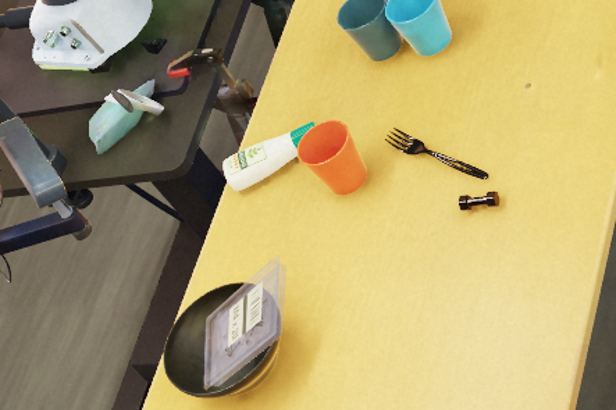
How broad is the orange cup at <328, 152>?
About 0.07 m.
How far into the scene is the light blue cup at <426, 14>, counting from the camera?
2.00 m.
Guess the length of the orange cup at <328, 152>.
About 0.10 m, I think.
